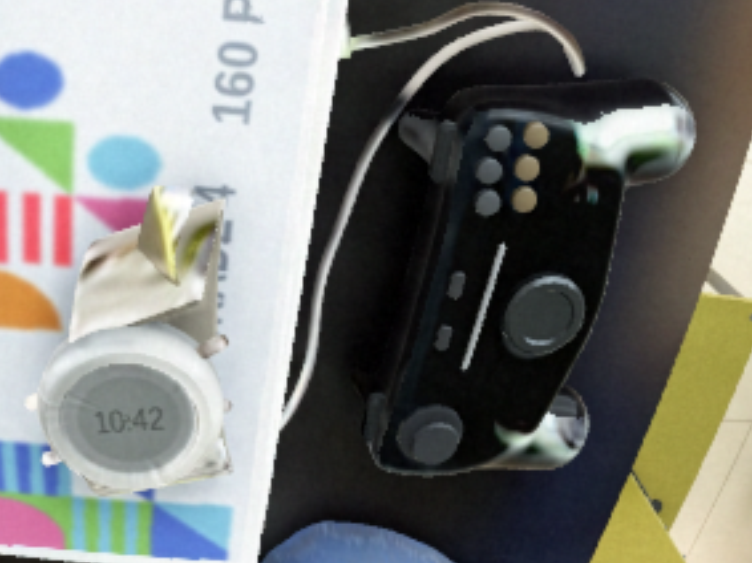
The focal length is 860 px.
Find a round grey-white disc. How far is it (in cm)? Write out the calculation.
Location: (107, 418)
Opposite edges: (124, 231), (131, 490)
Apparent size = sqrt((131 - 124)**2 + (490 - 231)**2) = 259 px
Actual size ~ 5.7 cm
Distance = focal length * actual size / apparent size = 860 * 5.7 / 259 = 18.9 cm
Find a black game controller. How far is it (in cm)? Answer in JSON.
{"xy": [551, 208], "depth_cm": 26.4}
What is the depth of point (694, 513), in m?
1.501
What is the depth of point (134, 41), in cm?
16.5
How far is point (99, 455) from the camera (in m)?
0.183
